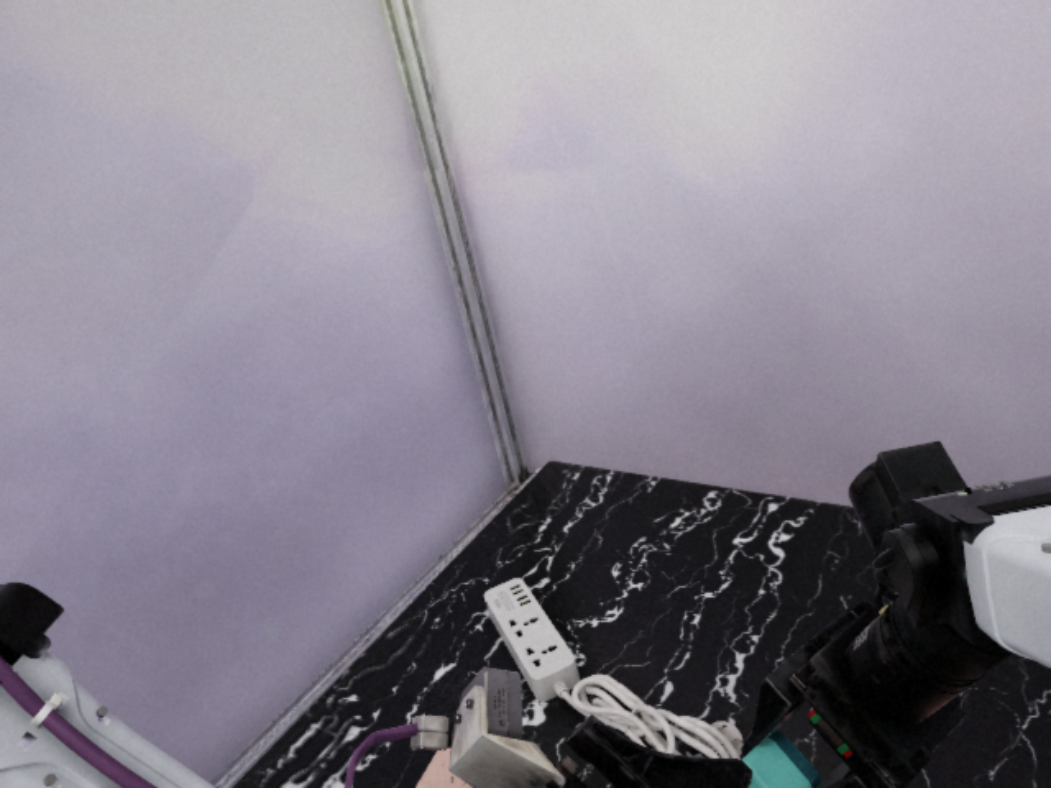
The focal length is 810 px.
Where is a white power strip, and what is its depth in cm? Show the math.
Location: (524, 631)
Edge pixels: (510, 652), (554, 627)
Apparent size = sqrt((554 - 510)^2 + (652 - 627)^2) = 51 px
Physical size ≈ 5.2 cm
Distance = focal length * physical size / apparent size = 810 * 5.2 / 51 = 82.6 cm
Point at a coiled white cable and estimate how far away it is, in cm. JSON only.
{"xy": [721, 746], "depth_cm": 67.7}
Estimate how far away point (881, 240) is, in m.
0.830
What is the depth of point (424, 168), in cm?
103.9
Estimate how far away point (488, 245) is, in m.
1.099
